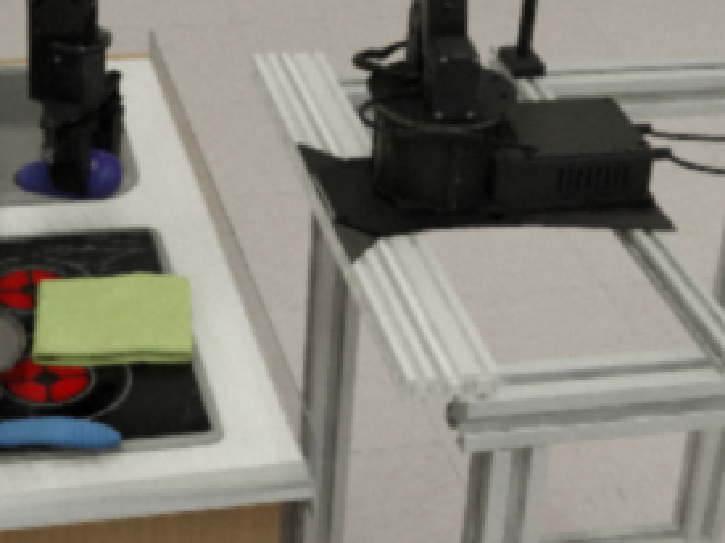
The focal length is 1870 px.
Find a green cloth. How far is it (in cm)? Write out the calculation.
Pixel: (135, 325)
Opposite edges: (34, 322), (189, 317)
Span in the image = √((189 - 34)² + (322 - 317)²) = 155 px
Actual span ≈ 10.3 cm
Depth = focal length × actual span / span in the image = 1870 × 10.3 / 155 = 124.3 cm
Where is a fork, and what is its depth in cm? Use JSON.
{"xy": [54, 425], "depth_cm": 112.7}
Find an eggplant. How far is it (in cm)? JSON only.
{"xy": [112, 172], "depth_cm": 128.3}
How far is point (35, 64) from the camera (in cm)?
126.0
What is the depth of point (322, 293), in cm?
164.2
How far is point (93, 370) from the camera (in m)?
1.217
